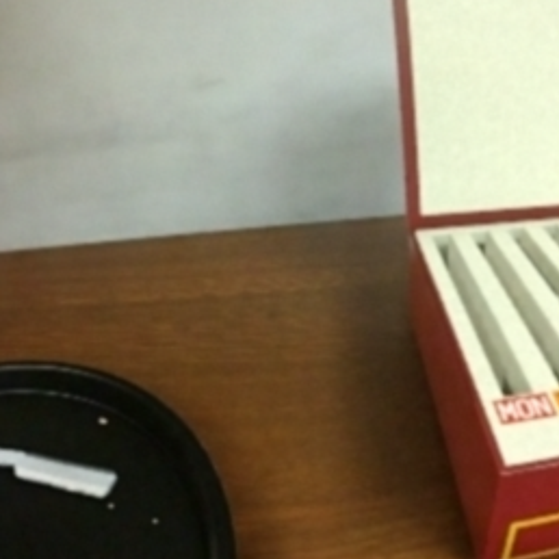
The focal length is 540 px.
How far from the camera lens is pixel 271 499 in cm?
28.3

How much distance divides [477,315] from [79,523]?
261 mm

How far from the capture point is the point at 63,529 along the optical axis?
0.268 m

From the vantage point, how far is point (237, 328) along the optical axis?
44.1 cm

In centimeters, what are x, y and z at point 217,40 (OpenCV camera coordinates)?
(-6.9, -24.5, 52.3)

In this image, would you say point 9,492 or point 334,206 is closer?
point 9,492

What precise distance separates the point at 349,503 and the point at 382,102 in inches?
16.35

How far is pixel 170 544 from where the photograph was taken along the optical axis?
0.842 ft

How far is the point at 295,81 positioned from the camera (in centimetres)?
53.9

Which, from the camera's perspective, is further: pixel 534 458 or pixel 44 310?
pixel 44 310

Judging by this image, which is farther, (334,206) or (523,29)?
(334,206)

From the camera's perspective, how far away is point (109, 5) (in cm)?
50.9

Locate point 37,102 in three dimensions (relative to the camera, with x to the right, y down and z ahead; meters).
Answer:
(-0.283, -0.195, 0.563)

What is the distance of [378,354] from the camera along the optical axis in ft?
1.265

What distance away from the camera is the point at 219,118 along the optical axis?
1.847 ft

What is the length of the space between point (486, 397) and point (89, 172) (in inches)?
20.49

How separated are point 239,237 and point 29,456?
0.349 meters

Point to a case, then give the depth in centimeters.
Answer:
[529,443], 19.4 centimeters
